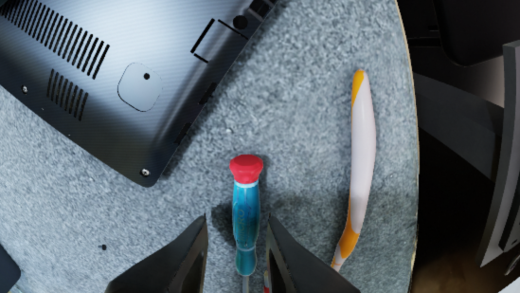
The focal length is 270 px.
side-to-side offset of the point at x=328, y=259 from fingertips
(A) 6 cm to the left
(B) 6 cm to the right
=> B
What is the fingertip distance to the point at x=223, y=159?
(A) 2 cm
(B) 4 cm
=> B
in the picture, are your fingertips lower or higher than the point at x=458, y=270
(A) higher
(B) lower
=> A
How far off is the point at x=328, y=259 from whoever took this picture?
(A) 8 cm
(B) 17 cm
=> B
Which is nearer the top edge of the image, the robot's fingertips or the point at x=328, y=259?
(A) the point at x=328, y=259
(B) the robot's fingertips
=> B
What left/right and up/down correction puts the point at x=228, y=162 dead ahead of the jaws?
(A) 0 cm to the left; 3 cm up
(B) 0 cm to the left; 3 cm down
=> A
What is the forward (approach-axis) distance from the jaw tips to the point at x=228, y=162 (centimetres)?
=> 1 cm
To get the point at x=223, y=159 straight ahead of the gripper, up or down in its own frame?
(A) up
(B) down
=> A
